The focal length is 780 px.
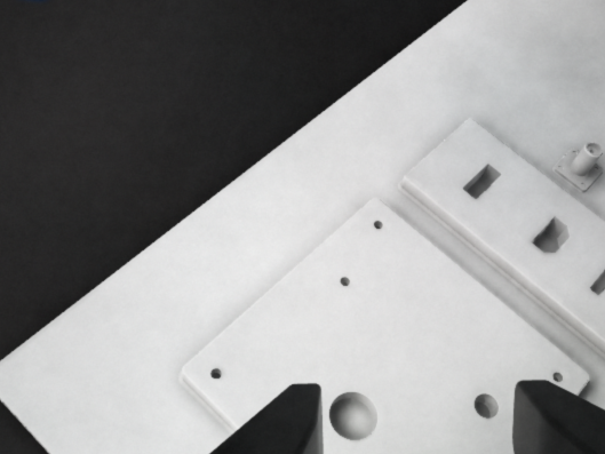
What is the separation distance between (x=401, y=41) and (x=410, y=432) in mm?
204

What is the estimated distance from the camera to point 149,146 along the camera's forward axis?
33.9 centimetres

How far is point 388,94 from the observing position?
0.362 meters

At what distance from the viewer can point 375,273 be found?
30.3 cm

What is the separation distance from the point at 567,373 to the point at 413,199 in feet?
0.311

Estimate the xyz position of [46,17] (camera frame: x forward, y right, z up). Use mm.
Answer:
(369, -120, 98)

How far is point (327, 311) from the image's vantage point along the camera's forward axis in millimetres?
292

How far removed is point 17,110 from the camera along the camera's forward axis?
13.36 inches

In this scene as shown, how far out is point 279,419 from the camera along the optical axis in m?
0.090

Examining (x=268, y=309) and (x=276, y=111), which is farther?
(x=276, y=111)

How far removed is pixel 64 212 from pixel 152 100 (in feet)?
0.225

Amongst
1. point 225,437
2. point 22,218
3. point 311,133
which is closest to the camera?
point 225,437

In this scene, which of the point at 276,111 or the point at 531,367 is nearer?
the point at 531,367

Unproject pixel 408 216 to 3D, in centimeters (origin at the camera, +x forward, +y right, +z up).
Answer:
(32.9, 4.5, 0.4)

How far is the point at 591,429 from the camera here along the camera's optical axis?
0.273ft

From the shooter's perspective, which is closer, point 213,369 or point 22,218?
point 213,369

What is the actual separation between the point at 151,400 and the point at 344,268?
88 mm

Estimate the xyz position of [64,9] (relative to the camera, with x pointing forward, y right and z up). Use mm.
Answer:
(373, -113, 103)

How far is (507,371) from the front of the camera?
11.39 inches

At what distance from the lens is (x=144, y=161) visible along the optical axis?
334mm

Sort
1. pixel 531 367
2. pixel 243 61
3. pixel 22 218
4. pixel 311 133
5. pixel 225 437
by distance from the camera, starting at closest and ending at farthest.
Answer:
pixel 225 437, pixel 531 367, pixel 22 218, pixel 311 133, pixel 243 61

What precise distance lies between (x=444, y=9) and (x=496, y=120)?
0.080 meters

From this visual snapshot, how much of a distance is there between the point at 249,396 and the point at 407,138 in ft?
0.467
